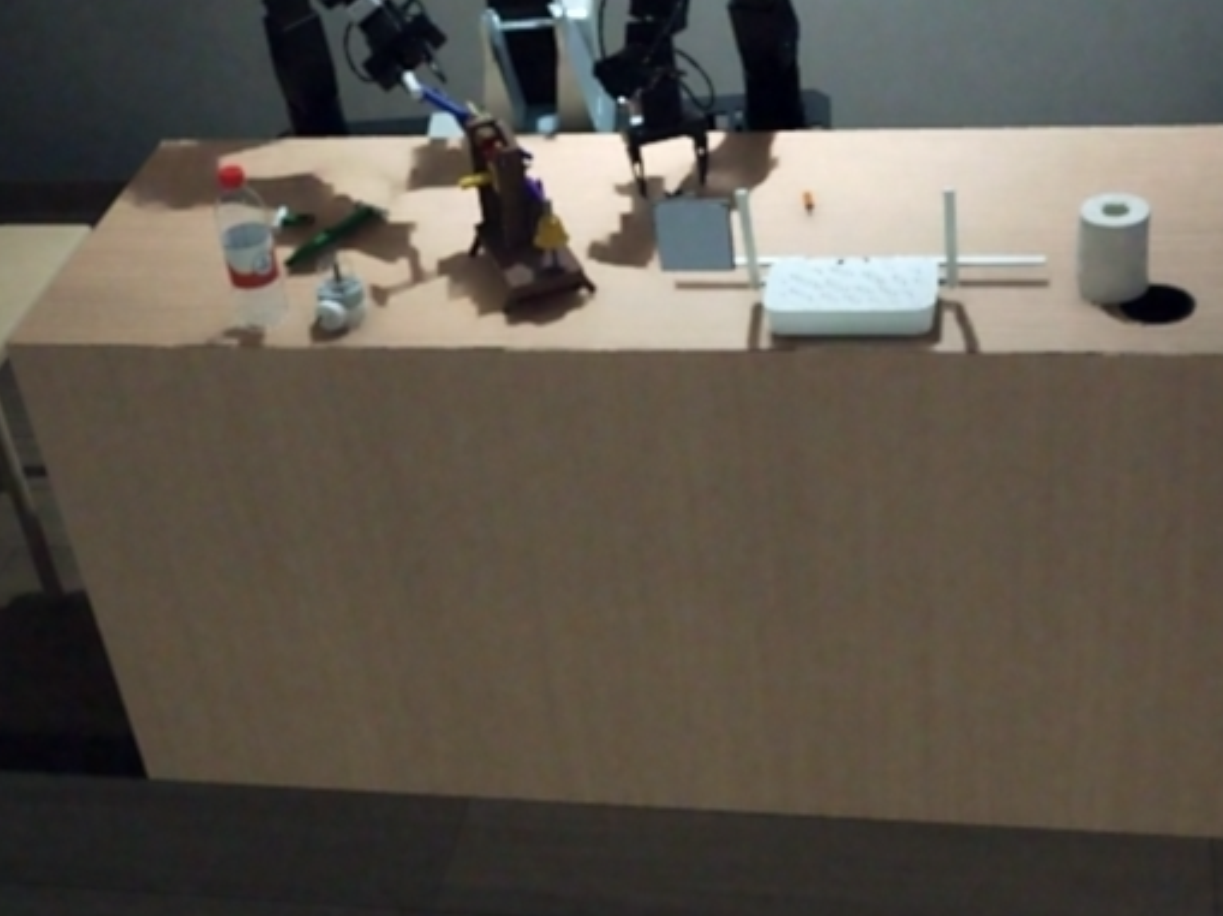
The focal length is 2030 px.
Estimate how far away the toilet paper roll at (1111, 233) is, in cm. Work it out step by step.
Real span ~ 12.4 cm
Endpoints: (1109, 302), (1113, 195)
Apparent span = sqrt((1113 - 1109)**2 + (302 - 195)**2) = 107 px
Depth = focal length * real span / apparent span = 2030 * 12.4 / 107 = 235.3 cm
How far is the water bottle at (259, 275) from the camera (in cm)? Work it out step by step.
Real span ~ 18.1 cm
Endpoints: (248, 187), (267, 331)
Apparent span = sqrt((267 - 248)**2 + (331 - 187)**2) = 145 px
Depth = focal length * real span / apparent span = 2030 * 18.1 / 145 = 253.4 cm
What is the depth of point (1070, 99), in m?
3.921
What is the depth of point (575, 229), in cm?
261.6
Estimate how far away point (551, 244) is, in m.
2.421
